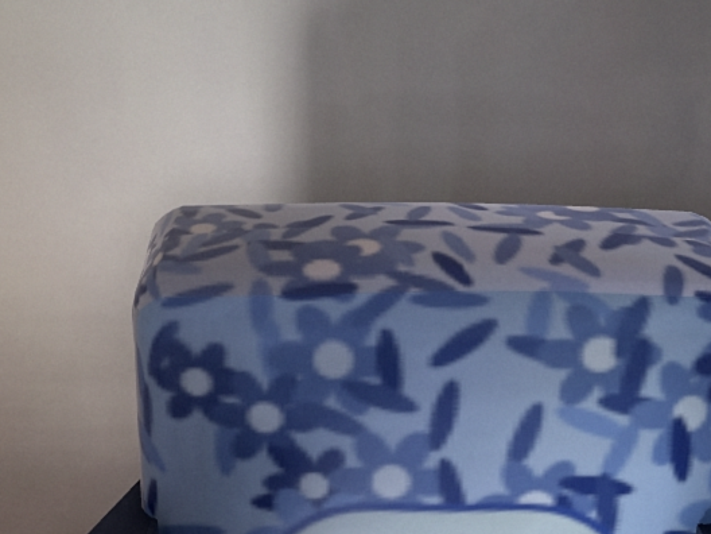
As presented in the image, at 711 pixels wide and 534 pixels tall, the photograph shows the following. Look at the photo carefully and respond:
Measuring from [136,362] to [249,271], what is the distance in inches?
0.45

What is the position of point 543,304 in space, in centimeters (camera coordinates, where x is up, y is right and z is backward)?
(-0.3, 1.4, -9.0)

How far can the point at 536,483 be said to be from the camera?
0.09 meters

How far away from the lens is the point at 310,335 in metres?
0.09

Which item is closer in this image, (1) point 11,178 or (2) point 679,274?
(2) point 679,274

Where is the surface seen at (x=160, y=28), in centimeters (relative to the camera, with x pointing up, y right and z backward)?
(2.4, -2.0, -12.7)

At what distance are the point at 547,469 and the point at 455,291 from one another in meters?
0.02

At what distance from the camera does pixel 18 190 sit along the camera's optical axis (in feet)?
0.44

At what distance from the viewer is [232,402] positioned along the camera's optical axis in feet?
0.30

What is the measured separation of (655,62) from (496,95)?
0.02 metres

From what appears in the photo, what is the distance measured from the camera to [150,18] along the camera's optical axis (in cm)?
12.7

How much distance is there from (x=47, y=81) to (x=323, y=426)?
5.7cm

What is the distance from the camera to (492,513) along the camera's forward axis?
9.4 centimetres

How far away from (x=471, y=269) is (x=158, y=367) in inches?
0.95

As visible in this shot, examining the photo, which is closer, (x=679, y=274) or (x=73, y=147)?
(x=679, y=274)

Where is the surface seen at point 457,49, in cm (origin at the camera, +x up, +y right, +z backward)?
(2.2, 1.0, -12.7)

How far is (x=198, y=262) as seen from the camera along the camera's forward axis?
93mm

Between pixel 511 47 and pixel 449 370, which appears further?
pixel 511 47

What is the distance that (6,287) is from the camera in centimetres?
14.0

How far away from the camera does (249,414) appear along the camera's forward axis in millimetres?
92
